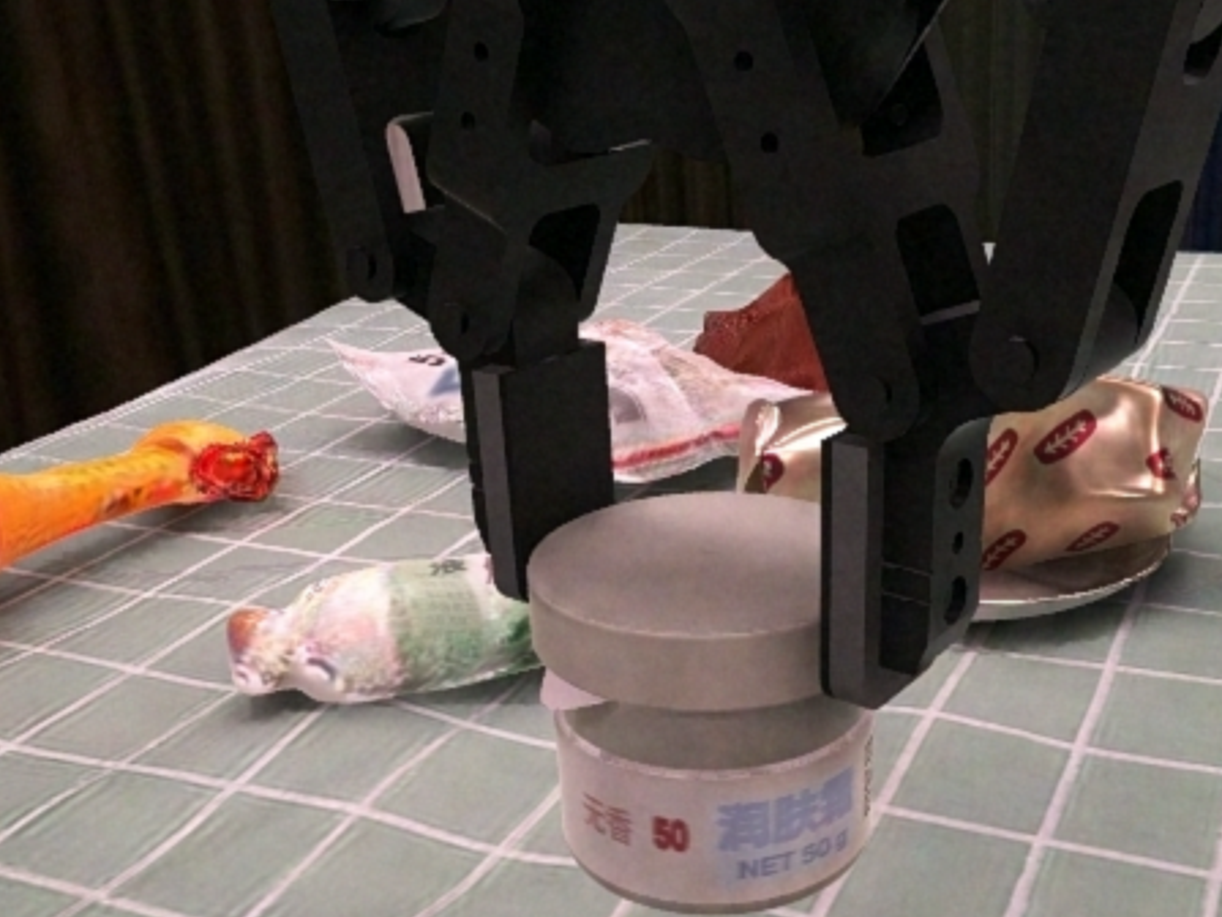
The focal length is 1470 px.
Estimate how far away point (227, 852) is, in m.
0.344
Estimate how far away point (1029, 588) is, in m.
0.468
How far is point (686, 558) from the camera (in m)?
0.212
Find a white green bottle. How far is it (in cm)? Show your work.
Pixel: (388, 609)
Opposite edges: (400, 562), (423, 692)
Span in pixels = √((423 − 400)² + (692 − 562)²) = 132 px
Physical span ≈ 3.7 cm
Distance = focal length × physical span / span in pixels = 1470 × 3.7 / 132 = 41.2 cm
